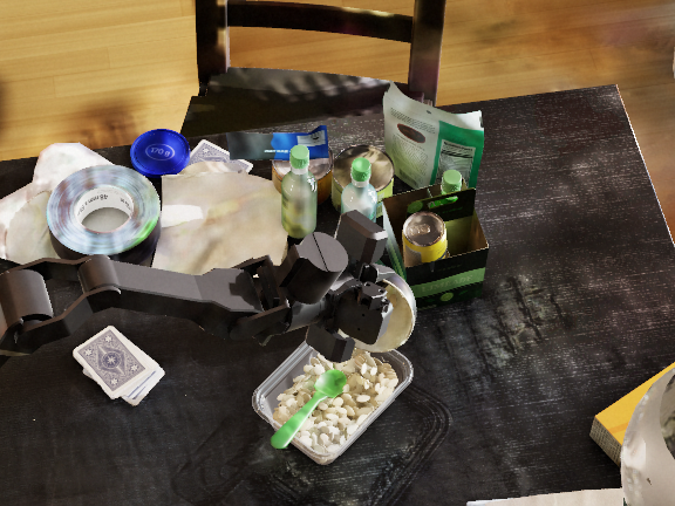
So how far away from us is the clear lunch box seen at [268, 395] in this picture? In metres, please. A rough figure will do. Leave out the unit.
2.2
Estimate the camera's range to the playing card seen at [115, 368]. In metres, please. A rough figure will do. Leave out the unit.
2.3
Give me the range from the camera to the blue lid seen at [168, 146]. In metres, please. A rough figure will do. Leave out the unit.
2.5
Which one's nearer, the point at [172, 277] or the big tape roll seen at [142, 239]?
point at [172, 277]
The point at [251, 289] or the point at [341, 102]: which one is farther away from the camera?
point at [341, 102]
